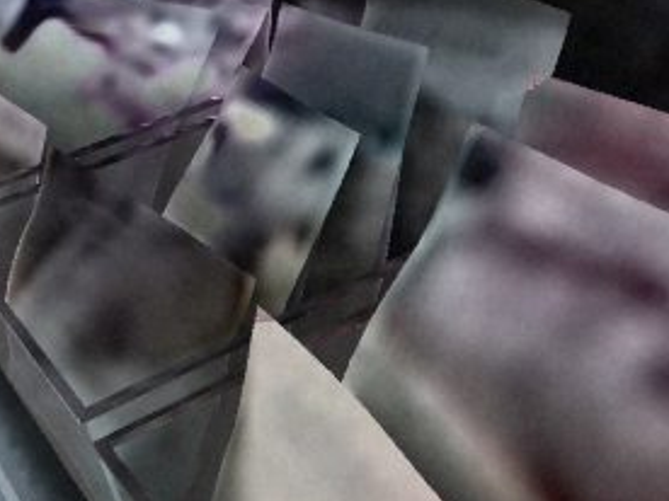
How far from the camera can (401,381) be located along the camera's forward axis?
7.16 inches

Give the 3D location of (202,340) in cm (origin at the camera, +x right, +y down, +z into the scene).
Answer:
(-2.9, 2.0, 24.0)

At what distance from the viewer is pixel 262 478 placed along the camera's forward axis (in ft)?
0.616

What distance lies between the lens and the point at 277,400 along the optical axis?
192mm

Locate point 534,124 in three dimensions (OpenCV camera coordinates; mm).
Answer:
(40, -25, 216)

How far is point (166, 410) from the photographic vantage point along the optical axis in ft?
0.707

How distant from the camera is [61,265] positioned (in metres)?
0.289

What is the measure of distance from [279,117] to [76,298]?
7.0 cm

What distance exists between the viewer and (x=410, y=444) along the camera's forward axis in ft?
0.565

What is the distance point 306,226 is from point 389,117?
31 mm

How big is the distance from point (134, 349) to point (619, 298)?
135mm

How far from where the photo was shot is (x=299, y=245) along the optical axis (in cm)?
23.5

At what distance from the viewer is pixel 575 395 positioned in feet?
0.481

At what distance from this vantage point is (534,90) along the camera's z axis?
219 mm

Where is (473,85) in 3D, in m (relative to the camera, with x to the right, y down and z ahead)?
(0.035, -0.041, 0.275)
